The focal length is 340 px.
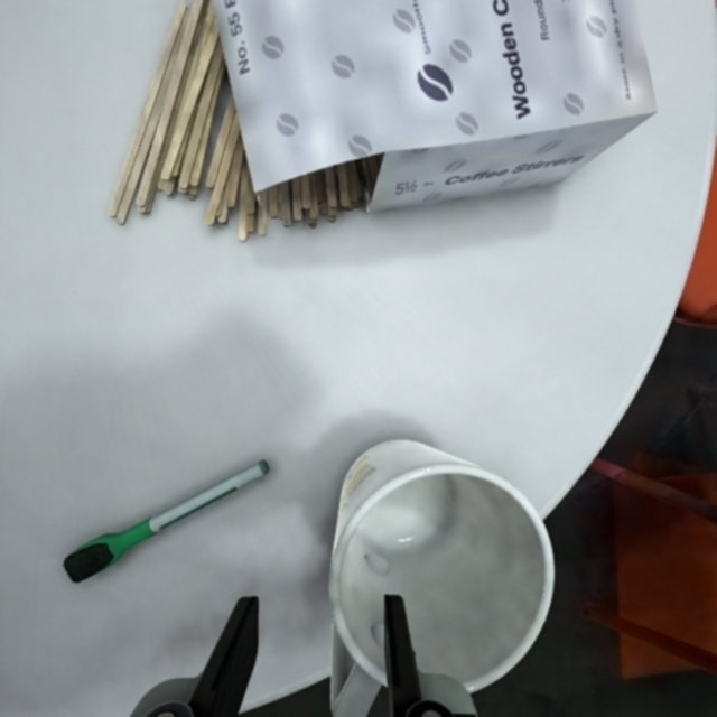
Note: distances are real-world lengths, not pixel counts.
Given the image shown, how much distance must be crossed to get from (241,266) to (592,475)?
4.009ft

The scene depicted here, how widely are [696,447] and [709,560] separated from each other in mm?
364

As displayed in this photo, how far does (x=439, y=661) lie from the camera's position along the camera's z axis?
0.489 ft

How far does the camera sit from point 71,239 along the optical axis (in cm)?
20.6

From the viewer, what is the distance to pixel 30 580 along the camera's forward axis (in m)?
0.203

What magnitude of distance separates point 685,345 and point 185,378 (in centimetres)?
144.3

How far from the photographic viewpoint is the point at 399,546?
0.717ft

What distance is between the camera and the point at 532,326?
0.777ft

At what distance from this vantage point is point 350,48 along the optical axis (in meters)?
0.155

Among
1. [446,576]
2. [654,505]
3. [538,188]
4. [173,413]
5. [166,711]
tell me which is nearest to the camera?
[166,711]

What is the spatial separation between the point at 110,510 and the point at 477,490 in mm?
219

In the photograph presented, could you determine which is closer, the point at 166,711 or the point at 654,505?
the point at 166,711

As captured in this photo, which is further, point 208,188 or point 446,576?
point 208,188

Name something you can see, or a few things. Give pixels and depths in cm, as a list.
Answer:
- stir stick [139, 165]: 20.8 cm

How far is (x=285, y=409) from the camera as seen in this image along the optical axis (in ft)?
0.719

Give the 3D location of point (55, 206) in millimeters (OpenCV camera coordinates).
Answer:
(-183, -92, 205)

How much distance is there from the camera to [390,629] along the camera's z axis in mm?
98

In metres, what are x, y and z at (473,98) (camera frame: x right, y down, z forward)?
(0.054, -0.122, 0.160)
